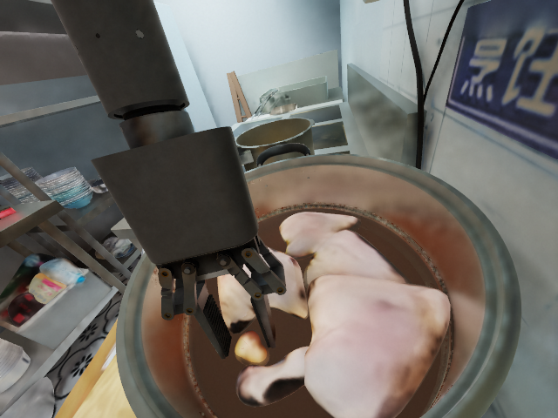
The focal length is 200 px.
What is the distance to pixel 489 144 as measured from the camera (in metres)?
0.178

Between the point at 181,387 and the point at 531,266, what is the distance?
0.278 meters

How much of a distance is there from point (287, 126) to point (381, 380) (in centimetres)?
65.9

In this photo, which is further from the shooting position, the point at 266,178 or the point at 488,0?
the point at 266,178

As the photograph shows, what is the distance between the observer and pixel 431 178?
20.1 cm

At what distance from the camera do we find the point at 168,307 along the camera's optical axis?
168mm

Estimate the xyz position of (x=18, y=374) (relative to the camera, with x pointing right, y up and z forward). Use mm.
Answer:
(-1211, -769, 937)

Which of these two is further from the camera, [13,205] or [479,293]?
[13,205]

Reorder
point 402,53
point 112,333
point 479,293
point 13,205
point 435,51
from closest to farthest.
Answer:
point 479,293 < point 435,51 < point 402,53 < point 112,333 < point 13,205

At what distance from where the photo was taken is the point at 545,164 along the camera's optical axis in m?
0.132

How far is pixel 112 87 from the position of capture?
0.347 feet

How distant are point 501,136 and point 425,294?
0.152 metres

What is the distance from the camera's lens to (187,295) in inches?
6.49

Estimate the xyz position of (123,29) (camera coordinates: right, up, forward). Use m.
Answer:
(-0.077, 0.089, 0.100)

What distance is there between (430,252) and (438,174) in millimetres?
113

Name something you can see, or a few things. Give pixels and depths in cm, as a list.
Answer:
- thick black cord [416, 57]: 29.0 cm

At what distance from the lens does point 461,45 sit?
20.4 cm

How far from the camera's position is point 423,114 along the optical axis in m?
0.277
